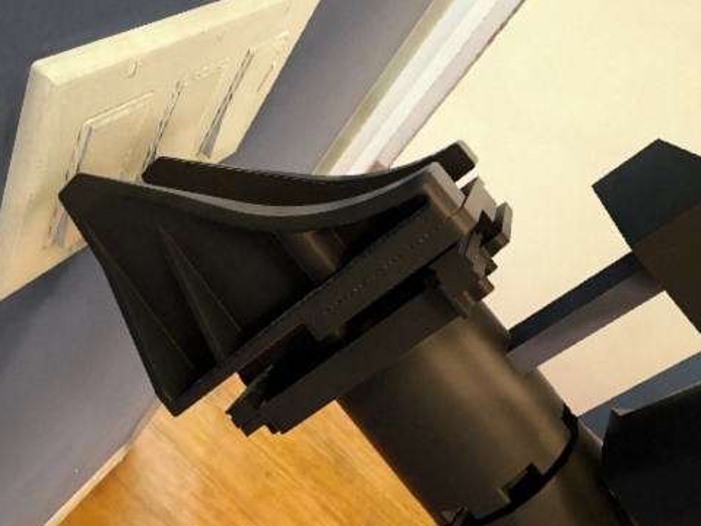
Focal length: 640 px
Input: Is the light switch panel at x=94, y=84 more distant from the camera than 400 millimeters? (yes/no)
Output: no
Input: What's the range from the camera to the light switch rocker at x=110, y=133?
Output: 206 millimeters
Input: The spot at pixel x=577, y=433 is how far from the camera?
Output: 199 millimeters
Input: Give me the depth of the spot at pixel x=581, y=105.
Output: 1361 millimeters
